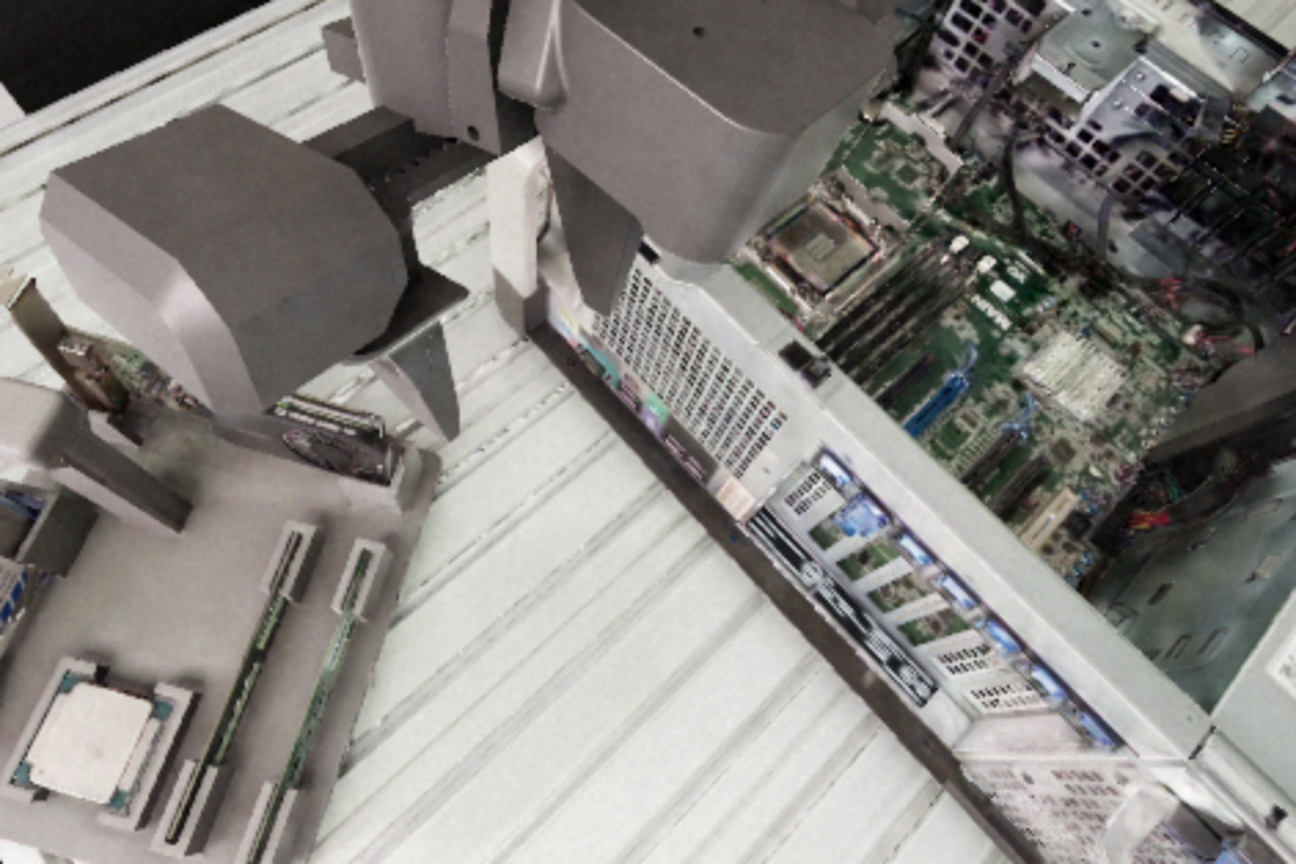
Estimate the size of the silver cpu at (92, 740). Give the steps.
True span ~ 5.3 cm
Edge pixels: (44, 719), (148, 766)
Apparent span = sqrt((148 - 44)**2 + (766 - 719)**2) = 114 px
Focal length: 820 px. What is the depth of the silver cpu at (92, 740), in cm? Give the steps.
Depth = focal length * true span / apparent span = 820 * 5.3 / 114 = 38.1 cm
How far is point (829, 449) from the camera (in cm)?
31.9
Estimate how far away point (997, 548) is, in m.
0.29
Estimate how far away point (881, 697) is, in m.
0.41
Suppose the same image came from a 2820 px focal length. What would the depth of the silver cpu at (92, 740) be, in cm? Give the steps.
Depth = focal length * true span / apparent span = 2820 * 5.3 / 114 = 131.1 cm
